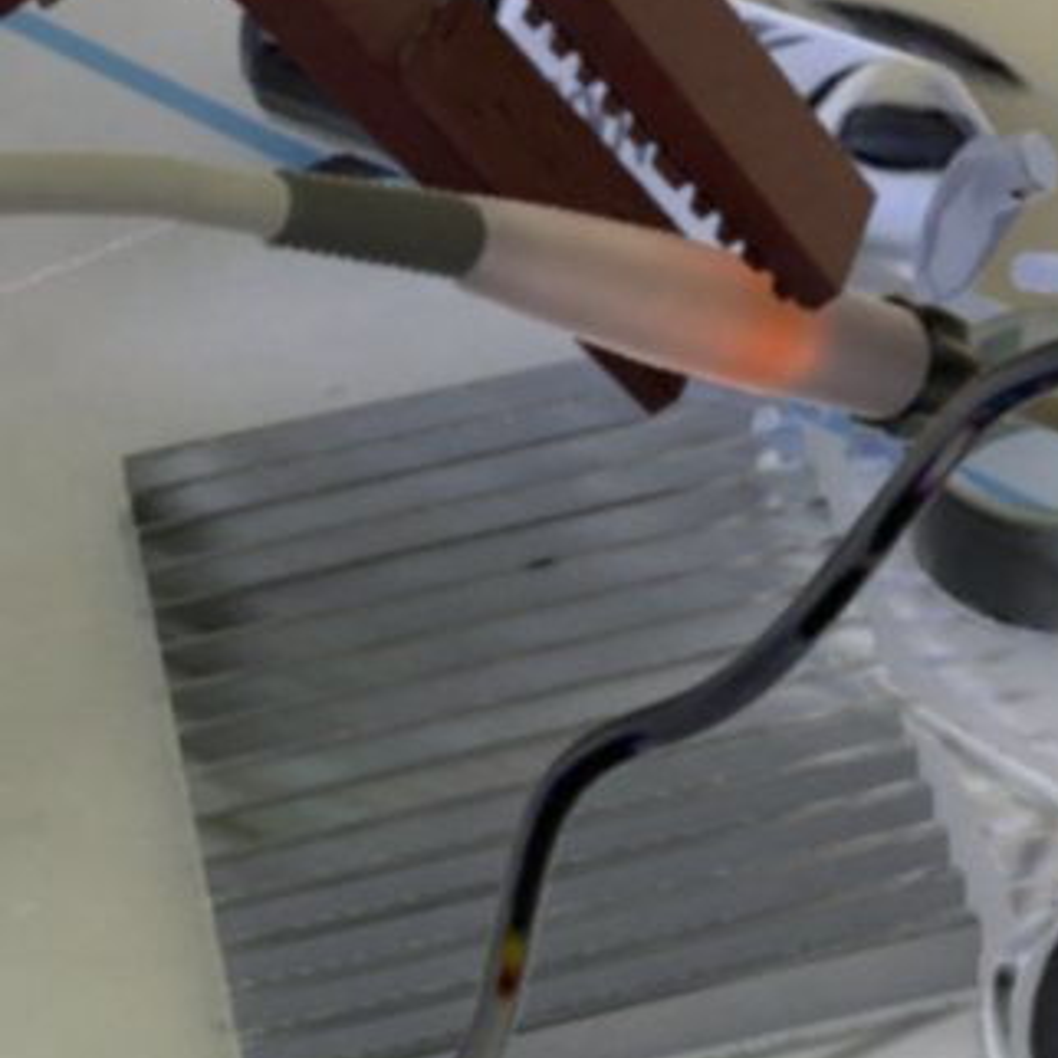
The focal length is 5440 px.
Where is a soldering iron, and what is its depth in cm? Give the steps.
Location: (681, 297)
Endpoints: (702, 377), (739, 260)
Apparent size = √((739 - 702)² + (377 - 260)²) = 123 px
Actual size ≈ 1.3 cm
Distance from the camera = focal length × actual size / apparent size = 5440 × 1.3 / 123 = 57.5 cm
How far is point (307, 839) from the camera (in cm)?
69.3
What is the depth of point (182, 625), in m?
0.730
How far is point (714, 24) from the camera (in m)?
0.555
